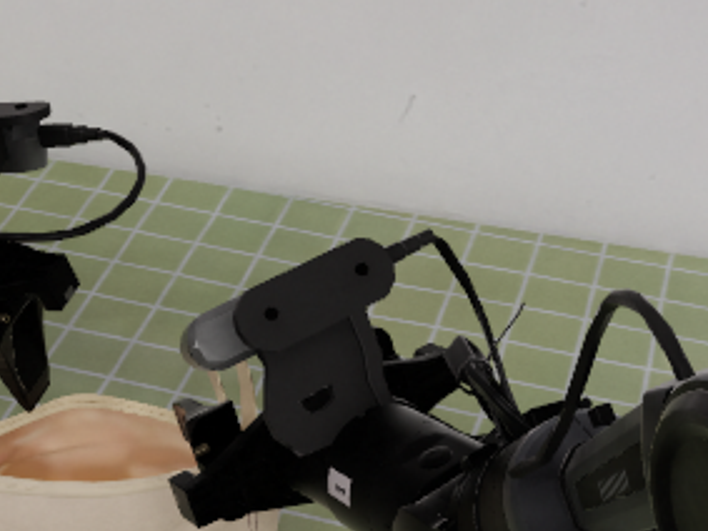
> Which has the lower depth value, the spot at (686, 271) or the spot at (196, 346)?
The spot at (196, 346) is closer to the camera.
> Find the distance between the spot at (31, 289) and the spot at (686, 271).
I'd say 563mm.
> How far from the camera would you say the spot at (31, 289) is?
Somewhere near 711mm.
